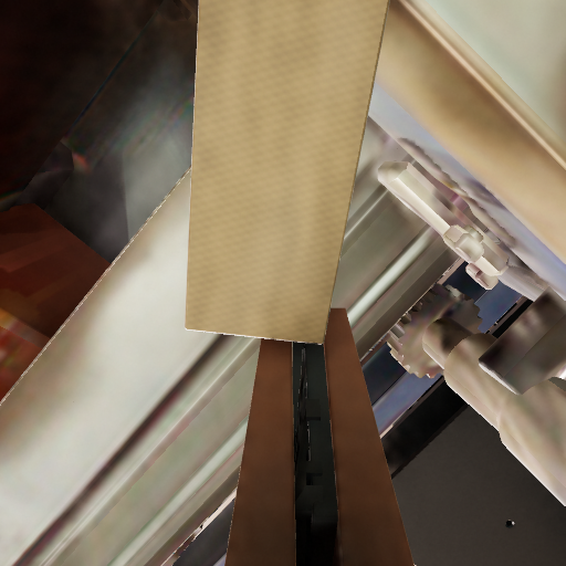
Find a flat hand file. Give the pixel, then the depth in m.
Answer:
[280,124], 0.068 m

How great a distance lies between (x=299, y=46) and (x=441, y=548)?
0.82 meters

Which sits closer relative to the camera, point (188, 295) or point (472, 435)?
point (188, 295)

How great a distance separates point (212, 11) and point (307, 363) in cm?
5.0

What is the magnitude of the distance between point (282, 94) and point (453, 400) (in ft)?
2.59

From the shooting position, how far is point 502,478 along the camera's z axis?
71.5 centimetres

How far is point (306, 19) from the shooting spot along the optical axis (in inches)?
2.53

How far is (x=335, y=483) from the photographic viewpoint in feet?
0.21

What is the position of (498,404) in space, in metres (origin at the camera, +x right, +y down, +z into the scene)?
(0.095, 0.054, 0.230)

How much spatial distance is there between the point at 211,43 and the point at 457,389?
0.23 metres

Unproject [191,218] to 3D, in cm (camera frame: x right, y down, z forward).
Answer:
(-1.3, -0.9, 7.2)

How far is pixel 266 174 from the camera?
0.231 feet

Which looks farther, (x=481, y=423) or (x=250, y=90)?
(x=481, y=423)

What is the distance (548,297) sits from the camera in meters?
0.23

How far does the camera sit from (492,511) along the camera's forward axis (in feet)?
2.39

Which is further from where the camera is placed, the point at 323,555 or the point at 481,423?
the point at 481,423

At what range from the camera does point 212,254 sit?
74 millimetres

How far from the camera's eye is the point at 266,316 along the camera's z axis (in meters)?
0.08
